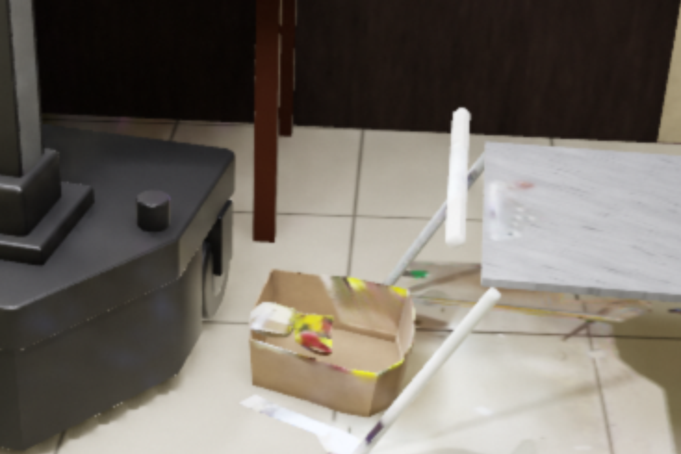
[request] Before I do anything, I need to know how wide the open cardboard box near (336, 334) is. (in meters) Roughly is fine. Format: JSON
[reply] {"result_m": 0.3}
